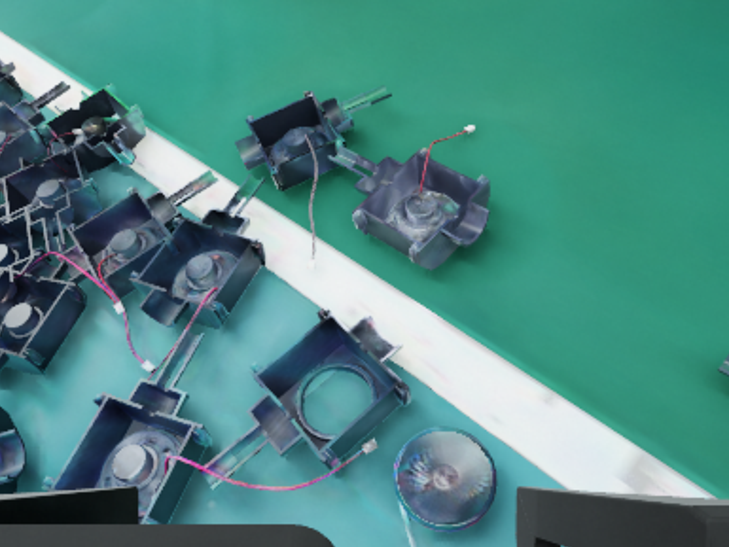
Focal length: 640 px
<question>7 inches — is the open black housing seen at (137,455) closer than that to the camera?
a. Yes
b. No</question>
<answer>b</answer>
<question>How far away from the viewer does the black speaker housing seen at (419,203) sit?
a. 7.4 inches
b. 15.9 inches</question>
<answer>b</answer>
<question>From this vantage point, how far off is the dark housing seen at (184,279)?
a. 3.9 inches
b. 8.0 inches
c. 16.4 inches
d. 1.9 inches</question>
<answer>c</answer>
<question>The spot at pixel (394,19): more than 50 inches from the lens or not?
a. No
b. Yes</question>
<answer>a</answer>
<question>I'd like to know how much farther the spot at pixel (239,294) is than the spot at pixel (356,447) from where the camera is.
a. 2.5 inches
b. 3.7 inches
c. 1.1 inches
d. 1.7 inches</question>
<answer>a</answer>
